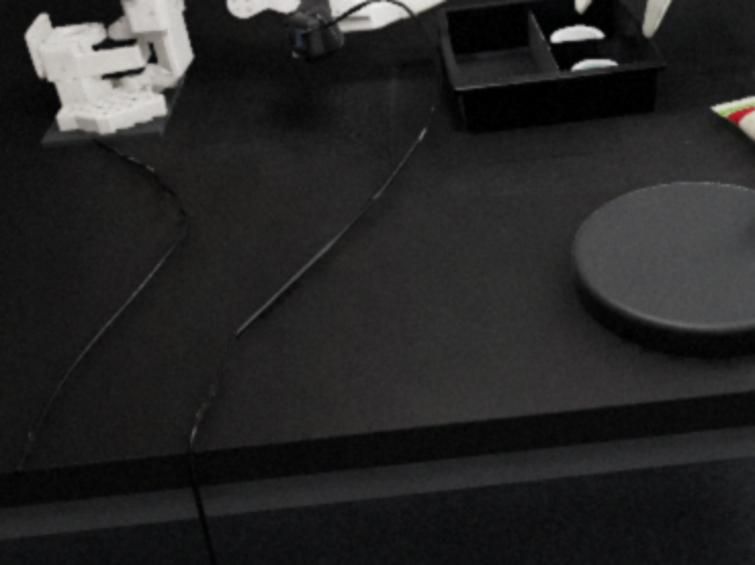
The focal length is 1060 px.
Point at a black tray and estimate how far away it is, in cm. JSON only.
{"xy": [504, 74], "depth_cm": 93.5}
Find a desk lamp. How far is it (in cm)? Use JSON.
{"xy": [629, 265], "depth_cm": 64.5}
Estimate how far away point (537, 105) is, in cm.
84.1
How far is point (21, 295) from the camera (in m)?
0.700
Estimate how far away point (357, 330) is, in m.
0.644
